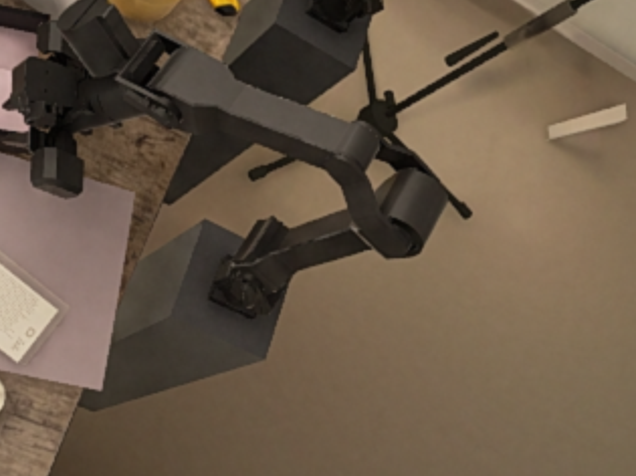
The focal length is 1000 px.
How far does the point at (87,285) sit from the lilac paper sheet located at (91,257)? Roughly is fine. -> Roughly 0.04 metres
what depth is the point at (101,307) at
Roughly is fine. -> Roughly 1.18 metres
From the camera, how far is the point at (253,113)? Roughly is fine. -> Roughly 0.94 metres
How far from the point at (271,31) is the point at (253,113)? Roughly is fine. -> Roughly 0.53 metres
Report the depth value at the lilac paper sheet located at (91,257). Roughly is fine. -> Roughly 1.19 metres
What's the camera's distance to the point at (87,285)? Roughly is fine. -> Roughly 1.18 metres
